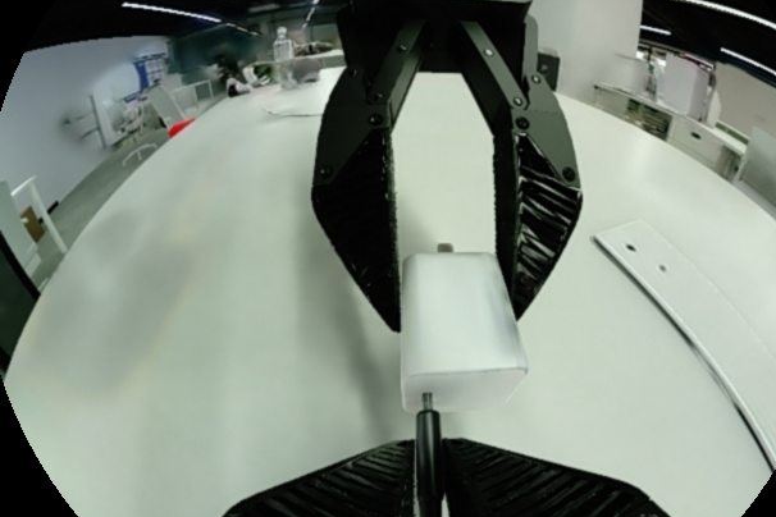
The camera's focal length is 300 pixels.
How far should I advance the hand so its fingertips are level with the long white flat strip at pixel <715, 347>? I need it in cm. The fingertips would draw even with the long white flat strip at pixel <715, 347> after a forward move of 5 cm.
Is the target, the long white flat strip at pixel <715, 347>, left or right of where the fingers are? To line up with the long white flat strip at pixel <715, 347>, the gripper must shift right.
